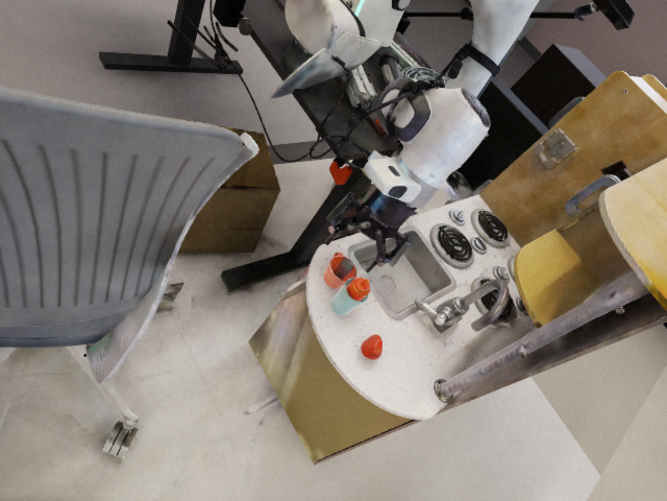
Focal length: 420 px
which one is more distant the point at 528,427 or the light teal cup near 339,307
the point at 528,427
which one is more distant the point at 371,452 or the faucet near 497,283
the point at 371,452
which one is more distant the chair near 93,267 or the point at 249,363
the point at 249,363
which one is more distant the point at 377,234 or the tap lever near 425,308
the tap lever near 425,308
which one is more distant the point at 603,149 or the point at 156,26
the point at 156,26
